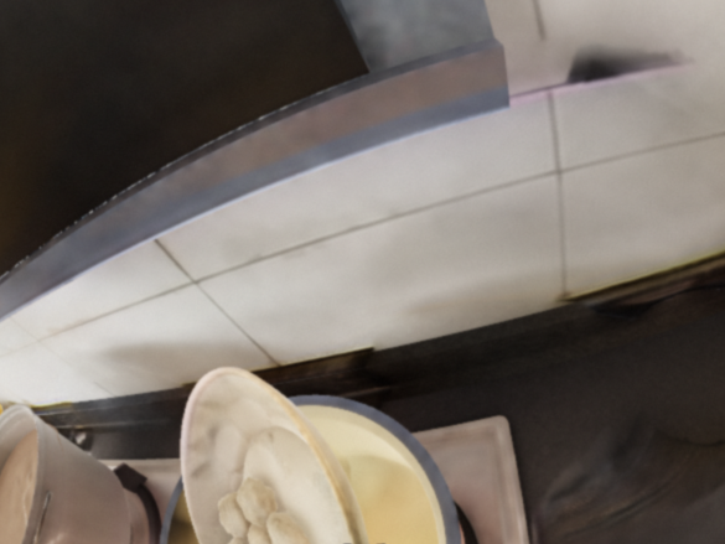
**How far apart, point to point, are the spot at (162, 497) and the spot at (512, 485)? Report lengths in cm. Roughly is fine. Tell me briefly.**
Taking depth into account, the spot at (162, 497) and the spot at (512, 485) are 45cm apart.

**How far apart, point to point, are the spot at (391, 43) and the spot at (352, 497)? Report lengths in cm. Roughly is fine. Tell me briefly.**
Taking depth into account, the spot at (391, 43) and the spot at (352, 497) are 18cm apart.

**How far apart, point to point, are the spot at (417, 19) and the spot at (321, 407)? Report lengths in cm. Roughly is fine. Tell me briefly.**
Taking depth into account, the spot at (417, 19) and the spot at (321, 407) are 24cm apart.

**Estimate depth: the spot at (512, 485). Report lengths in cm. Roughly is fine. Tell me briefly.**
The spot at (512, 485) has a depth from the camera of 32cm.

**Depth estimate for the spot at (162, 497), please. Report lengths in cm. Roughly is fine. Tell me briefly.**
From where the picture was taken, the spot at (162, 497) is about 46cm away.

**how far away is the spot at (391, 43) from the camera in this shot
Report lengths in cm. Roughly is fine. Tell me briefly.**
The spot at (391, 43) lies at roughly 15cm from the camera.

**How far off is the spot at (352, 497) from whoever took this picture? Report lengths in cm. Roughly is fine. Tell me briefly.**
The spot at (352, 497) is at a depth of 15cm.

